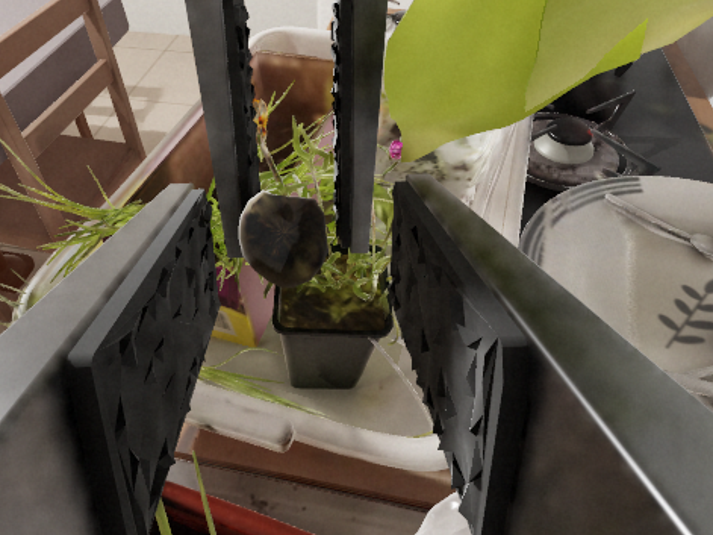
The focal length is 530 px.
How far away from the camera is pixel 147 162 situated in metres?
0.383

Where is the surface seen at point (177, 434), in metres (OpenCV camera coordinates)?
(-0.021, 0.020, 0.061)

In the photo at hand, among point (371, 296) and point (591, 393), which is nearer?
point (591, 393)

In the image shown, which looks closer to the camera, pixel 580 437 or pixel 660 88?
pixel 580 437

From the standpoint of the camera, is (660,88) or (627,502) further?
(660,88)

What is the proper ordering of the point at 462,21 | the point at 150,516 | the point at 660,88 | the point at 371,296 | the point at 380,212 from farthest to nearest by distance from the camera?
1. the point at 660,88
2. the point at 380,212
3. the point at 371,296
4. the point at 462,21
5. the point at 150,516

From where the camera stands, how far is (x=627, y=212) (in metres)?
0.447

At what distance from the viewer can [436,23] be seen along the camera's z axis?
71 mm

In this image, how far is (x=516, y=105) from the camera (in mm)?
82

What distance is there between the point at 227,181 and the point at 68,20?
1.254 meters

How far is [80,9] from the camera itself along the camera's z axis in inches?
44.13

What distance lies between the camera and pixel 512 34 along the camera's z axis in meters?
0.071

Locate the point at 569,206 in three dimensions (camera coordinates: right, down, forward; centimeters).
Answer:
(17.0, -4.9, 44.1)

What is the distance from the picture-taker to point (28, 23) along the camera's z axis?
0.982 meters

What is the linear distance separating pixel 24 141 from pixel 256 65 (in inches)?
30.73

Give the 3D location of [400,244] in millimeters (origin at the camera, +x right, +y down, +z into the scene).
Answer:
(7, -4, 83)

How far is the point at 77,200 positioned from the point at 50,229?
14.0 cm

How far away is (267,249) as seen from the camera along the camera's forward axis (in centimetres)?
9.7

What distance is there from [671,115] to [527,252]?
418 millimetres

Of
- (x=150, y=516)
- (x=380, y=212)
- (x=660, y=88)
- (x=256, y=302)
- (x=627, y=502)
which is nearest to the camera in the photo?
(x=627, y=502)

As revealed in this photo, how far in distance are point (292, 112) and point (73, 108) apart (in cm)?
87.5

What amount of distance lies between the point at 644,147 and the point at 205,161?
1.633ft

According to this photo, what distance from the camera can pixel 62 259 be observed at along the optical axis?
31.6 cm
